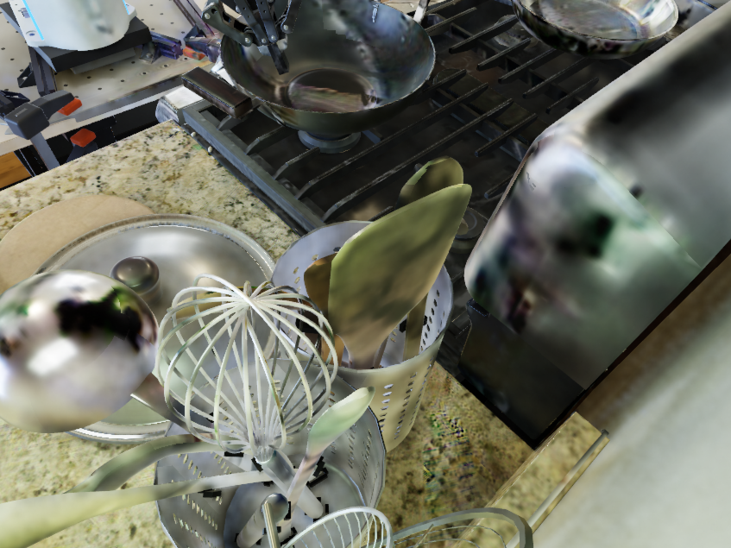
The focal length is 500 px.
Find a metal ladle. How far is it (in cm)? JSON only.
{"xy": [40, 358], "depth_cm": 22.2}
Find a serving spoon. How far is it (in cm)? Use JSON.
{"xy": [5, 525], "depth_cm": 16.3}
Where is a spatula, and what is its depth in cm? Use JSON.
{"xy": [373, 272], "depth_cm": 21.7}
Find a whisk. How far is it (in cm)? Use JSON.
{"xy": [271, 456], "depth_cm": 28.4}
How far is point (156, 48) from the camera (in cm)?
88.6
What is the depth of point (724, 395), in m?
0.198
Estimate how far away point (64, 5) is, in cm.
77.1
